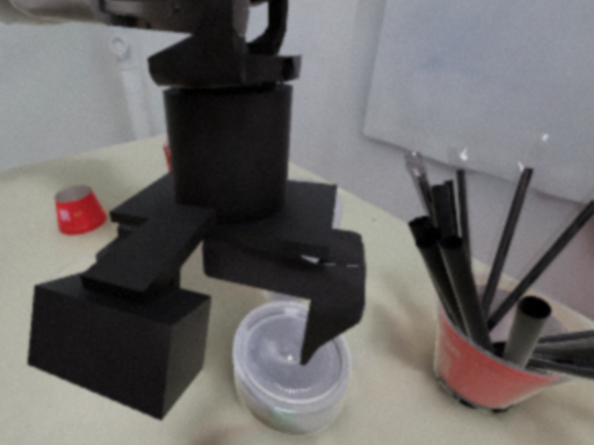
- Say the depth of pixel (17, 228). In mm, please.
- ~426 mm.
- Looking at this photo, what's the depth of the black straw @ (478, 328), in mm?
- ~253 mm.
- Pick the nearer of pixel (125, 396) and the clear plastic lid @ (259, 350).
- Pixel (125, 396).
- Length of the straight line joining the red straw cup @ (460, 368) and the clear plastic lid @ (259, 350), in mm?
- ~157 mm.
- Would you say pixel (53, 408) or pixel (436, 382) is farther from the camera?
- Pixel (436, 382).
